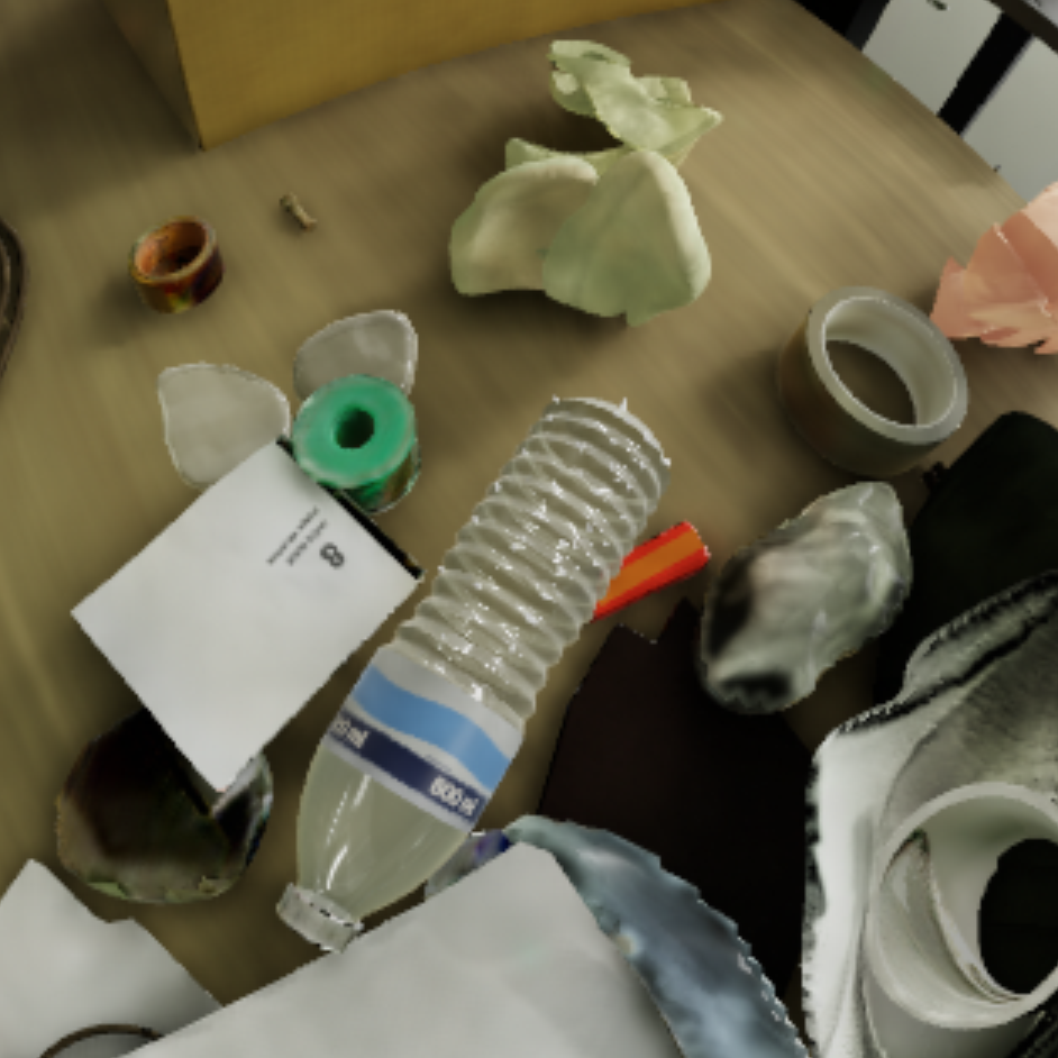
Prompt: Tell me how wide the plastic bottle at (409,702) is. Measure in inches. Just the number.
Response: 1.9

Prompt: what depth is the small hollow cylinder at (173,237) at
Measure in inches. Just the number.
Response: 12.3

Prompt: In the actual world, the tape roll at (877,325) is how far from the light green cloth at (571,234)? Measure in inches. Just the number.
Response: 6.8

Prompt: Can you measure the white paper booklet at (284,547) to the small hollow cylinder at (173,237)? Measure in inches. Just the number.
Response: 7.8

